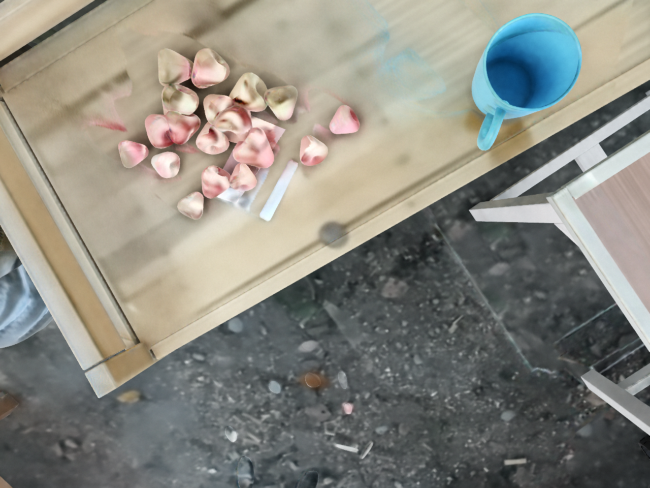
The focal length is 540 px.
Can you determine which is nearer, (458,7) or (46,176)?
(458,7)

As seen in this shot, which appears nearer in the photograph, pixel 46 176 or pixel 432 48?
pixel 432 48

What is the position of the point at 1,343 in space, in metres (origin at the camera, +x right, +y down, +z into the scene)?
(-0.736, 0.227, 1.229)

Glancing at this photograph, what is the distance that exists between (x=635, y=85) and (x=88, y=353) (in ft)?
2.167

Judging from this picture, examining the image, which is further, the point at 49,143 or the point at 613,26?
the point at 49,143

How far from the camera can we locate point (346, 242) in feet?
2.082

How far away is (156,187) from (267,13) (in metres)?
0.243

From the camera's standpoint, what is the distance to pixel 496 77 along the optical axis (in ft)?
2.005

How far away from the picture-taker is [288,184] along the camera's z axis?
0.638 metres

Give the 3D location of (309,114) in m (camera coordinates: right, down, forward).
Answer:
(-0.019, -0.152, 0.635)

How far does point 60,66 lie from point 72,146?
0.096 meters

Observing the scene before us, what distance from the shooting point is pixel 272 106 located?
611mm

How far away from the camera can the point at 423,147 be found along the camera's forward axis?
62.7 centimetres

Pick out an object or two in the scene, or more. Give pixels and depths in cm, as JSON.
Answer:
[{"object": "fruit", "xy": [186, 207], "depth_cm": 61.9}, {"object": "blue mug", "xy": [550, 49], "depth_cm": 55.1}]

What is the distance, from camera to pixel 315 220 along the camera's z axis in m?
0.638

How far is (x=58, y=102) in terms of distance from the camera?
0.654 m

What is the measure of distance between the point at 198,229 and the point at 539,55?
0.428m

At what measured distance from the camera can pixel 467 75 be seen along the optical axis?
0.621 m
